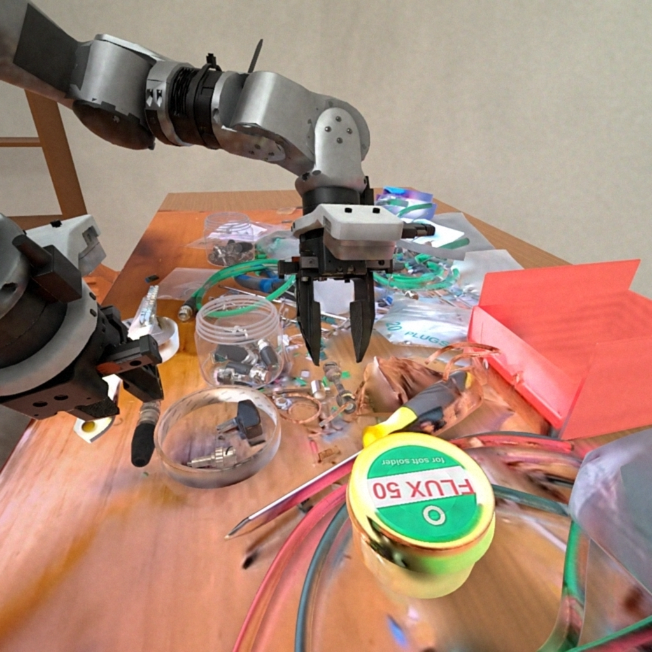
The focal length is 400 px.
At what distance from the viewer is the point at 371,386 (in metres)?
0.319

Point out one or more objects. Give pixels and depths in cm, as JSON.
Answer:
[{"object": "red cable", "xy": [255, 614], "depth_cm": 18.1}]

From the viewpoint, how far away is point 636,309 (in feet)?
1.247

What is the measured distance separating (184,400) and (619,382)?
0.981 feet

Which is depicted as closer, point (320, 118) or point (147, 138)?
point (320, 118)

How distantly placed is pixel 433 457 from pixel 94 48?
38.8cm

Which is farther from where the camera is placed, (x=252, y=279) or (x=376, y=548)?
(x=252, y=279)

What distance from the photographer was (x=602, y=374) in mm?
254

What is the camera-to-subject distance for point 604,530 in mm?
200

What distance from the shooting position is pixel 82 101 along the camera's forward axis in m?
0.315

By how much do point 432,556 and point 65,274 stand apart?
19.8cm

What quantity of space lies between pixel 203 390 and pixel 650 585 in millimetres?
276

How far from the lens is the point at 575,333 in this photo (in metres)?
0.397

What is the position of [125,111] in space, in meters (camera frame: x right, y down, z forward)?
(-0.161, -0.173, 0.321)

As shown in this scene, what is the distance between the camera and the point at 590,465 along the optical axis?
0.234 meters

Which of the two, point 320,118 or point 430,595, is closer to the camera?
point 430,595

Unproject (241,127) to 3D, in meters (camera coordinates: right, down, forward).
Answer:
(-0.063, -0.149, 0.299)

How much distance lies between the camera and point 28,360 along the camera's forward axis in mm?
171
